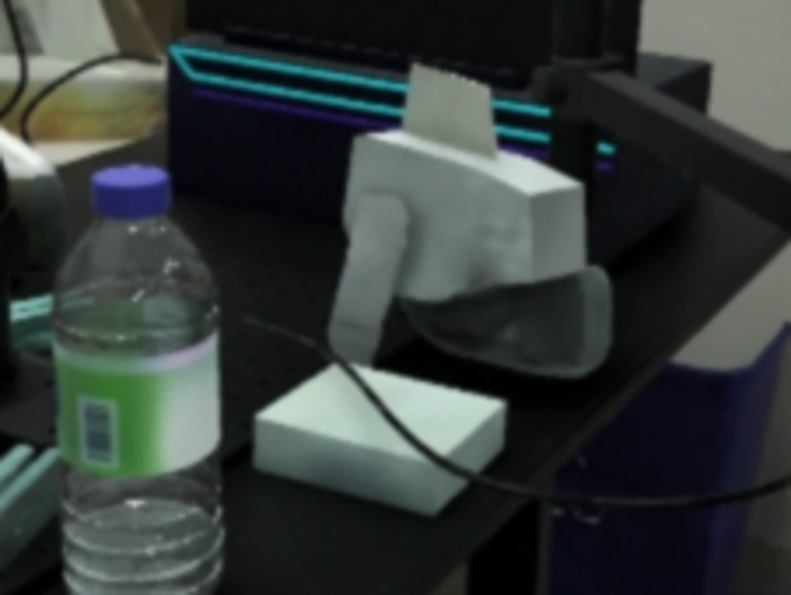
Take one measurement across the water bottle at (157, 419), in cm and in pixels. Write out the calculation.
Actual size ≈ 6.5 cm
Edges: (56, 421), (220, 418)
Size in pixels = sqrt((220 - 56)^2 + (421 - 418)^2) = 164 px
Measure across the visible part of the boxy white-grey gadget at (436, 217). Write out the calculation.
Actual size ≈ 13.9 cm
Edges: (343, 212), (583, 225)
Size in pixels = sqrt((583 - 343)^2 + (225 - 212)^2) = 240 px
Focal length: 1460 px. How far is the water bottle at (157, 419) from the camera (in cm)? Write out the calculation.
Distance from the camera = focal length * actual size / size in pixels = 1460 * 6.5 / 164 = 57.9 cm
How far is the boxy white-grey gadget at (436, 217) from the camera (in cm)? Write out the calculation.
Distance from the camera = focal length * actual size / size in pixels = 1460 * 13.9 / 240 = 84.6 cm
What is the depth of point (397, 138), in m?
0.830
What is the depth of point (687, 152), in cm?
72.7
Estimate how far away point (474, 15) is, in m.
1.076
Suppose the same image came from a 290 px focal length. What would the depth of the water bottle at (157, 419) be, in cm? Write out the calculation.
Distance from the camera = focal length * actual size / size in pixels = 290 * 6.5 / 164 = 11.5 cm
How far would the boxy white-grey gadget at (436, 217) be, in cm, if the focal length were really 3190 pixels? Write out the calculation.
Distance from the camera = focal length * actual size / size in pixels = 3190 * 13.9 / 240 = 184.8 cm
